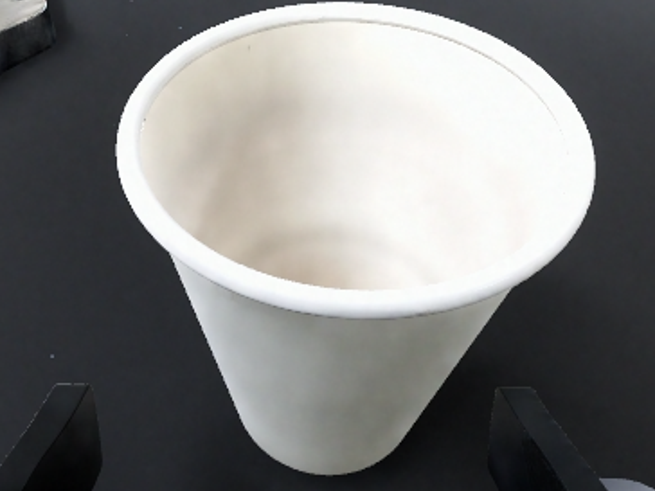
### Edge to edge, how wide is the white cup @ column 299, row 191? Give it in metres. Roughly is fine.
0.08 metres

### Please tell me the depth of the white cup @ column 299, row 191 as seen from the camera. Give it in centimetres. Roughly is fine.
18 centimetres

